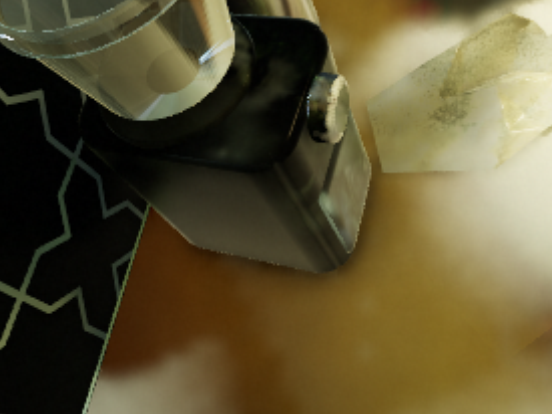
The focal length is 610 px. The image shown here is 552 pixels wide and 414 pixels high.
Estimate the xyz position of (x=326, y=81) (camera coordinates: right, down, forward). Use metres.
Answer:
(0.029, -0.072, 0.344)

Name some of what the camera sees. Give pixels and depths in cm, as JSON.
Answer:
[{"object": "coffee grinder", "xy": [195, 95], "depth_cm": 33.9}, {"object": "crumpled off-white sheet", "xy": [452, 111], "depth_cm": 48.7}]

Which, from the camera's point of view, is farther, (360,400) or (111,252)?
(111,252)

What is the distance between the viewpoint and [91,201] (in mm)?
479

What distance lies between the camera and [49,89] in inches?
16.96

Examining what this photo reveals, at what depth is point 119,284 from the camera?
20.43 inches

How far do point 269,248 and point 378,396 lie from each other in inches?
5.14

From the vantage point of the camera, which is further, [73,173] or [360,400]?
[73,173]

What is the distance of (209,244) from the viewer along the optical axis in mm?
496

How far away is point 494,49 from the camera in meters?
0.51

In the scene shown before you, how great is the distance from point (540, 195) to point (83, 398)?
1.259 ft

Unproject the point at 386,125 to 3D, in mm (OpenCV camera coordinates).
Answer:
(95, -70, 514)

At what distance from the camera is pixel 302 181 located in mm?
364

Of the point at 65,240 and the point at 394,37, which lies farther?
the point at 394,37

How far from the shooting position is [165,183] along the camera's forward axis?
400 mm

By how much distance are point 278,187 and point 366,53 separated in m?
0.26

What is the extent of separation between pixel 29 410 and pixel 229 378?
0.14 meters

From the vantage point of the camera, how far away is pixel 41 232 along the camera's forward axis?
430 mm
